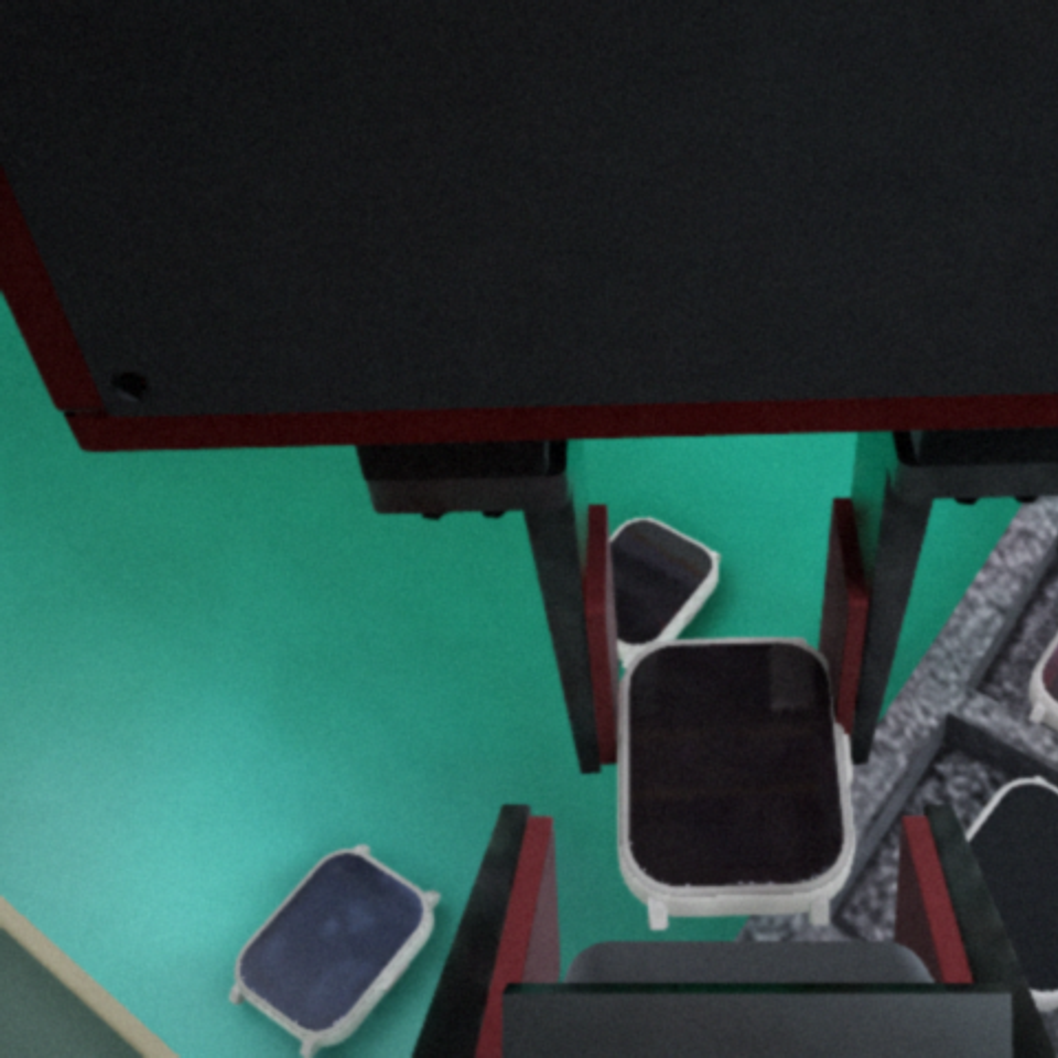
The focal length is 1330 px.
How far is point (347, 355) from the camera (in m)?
0.152
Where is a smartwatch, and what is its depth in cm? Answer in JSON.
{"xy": [774, 816], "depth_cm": 21.3}
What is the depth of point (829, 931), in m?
0.292
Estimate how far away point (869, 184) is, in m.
0.138
